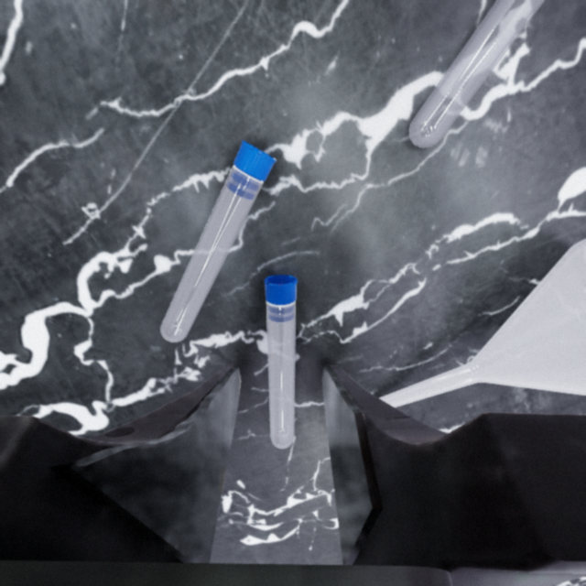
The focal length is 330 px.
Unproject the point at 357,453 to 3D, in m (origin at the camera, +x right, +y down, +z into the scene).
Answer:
(0.016, 0.040, 0.083)

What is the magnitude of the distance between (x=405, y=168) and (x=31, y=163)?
139mm

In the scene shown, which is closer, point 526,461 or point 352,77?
point 526,461

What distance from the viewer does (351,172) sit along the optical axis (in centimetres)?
12.4

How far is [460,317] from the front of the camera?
0.473 ft

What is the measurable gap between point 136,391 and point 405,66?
0.174 metres

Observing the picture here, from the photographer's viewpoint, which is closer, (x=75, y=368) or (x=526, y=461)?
(x=526, y=461)

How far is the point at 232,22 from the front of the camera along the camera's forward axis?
4.26 inches

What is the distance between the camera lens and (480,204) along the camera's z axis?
128mm

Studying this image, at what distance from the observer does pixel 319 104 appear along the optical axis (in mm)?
116

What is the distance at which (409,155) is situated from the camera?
0.122 meters

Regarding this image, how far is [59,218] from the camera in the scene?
0.429ft

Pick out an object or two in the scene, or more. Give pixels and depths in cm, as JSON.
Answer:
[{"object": "clear test tube", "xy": [457, 82], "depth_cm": 10.3}]

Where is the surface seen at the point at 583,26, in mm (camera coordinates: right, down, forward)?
(94, -87, 108)

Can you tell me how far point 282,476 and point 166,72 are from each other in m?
0.189

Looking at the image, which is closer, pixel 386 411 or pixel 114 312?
pixel 386 411

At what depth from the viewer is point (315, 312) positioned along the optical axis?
0.473ft

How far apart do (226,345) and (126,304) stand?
4.6 centimetres
